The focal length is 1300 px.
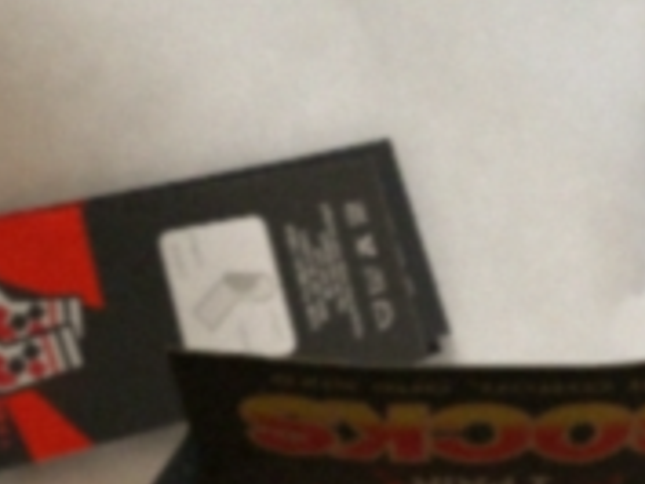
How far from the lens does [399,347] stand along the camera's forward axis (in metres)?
0.386

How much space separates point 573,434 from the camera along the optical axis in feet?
0.455

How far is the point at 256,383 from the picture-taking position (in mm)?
135

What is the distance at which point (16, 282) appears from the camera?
352mm

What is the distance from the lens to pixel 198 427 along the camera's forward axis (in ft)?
0.477

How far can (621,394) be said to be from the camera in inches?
5.19

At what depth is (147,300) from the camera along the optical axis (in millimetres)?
361

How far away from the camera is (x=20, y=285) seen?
352 millimetres

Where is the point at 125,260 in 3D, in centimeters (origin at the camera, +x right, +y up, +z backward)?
(-5.4, -0.5, -36.2)

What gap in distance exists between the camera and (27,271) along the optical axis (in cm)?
35.3
